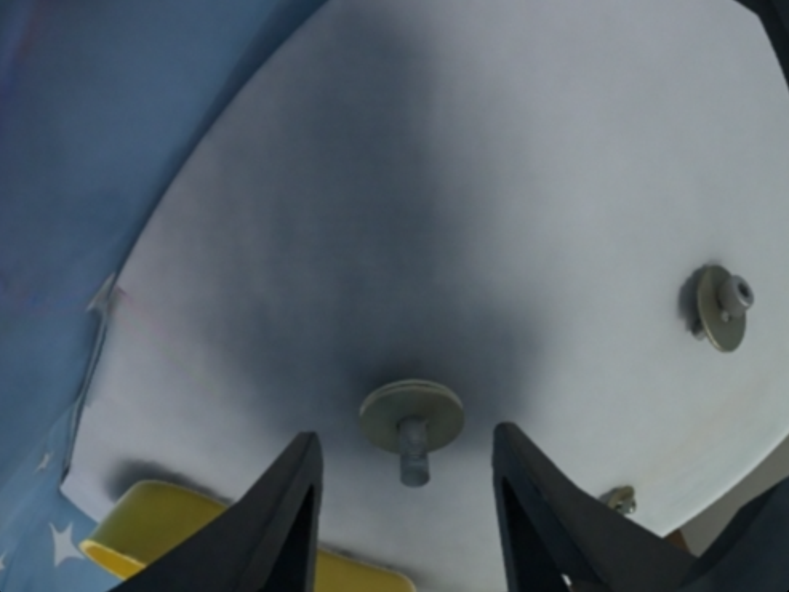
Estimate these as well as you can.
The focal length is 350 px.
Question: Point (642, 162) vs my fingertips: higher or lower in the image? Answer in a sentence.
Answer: In the image, point (642, 162) appears higher than the fingertips.

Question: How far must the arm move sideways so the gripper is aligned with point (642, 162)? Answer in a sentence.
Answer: The lateral shift required before the jaws line up with point (642, 162) is 0.067 m to the right.

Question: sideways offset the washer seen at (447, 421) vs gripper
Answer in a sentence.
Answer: To be in line with the washer seen at (447, 421), the fingertips should slide 0.012 m to the right.

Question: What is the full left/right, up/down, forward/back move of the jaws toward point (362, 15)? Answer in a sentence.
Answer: The move that takes the tool tip to point (362, 15), in its own frame, is 0.011 m to the left, 0.109 m up and 0.022 m forward.

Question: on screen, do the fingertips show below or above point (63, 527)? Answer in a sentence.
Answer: In the picture, the fingertips are above point (63, 527).

